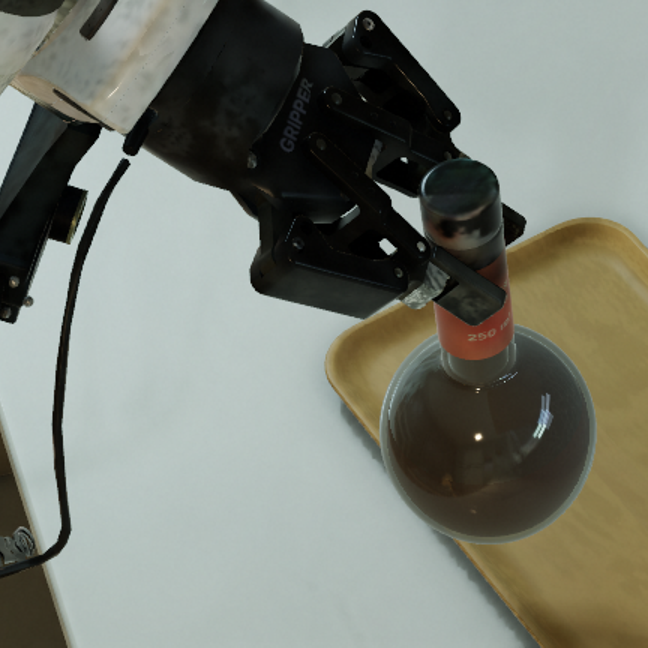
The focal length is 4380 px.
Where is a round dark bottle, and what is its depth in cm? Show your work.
Position in the image: (486, 453)
Edges: (381, 445), (563, 351)
Apparent size = √((563 − 381)² + (445 − 351)²) = 205 px
Physical size ≈ 8.6 cm
Depth = focal length × physical size / apparent size = 4380 × 8.6 / 205 = 183.7 cm
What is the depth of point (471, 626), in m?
1.889
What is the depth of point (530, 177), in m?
2.068
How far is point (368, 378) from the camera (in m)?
1.982
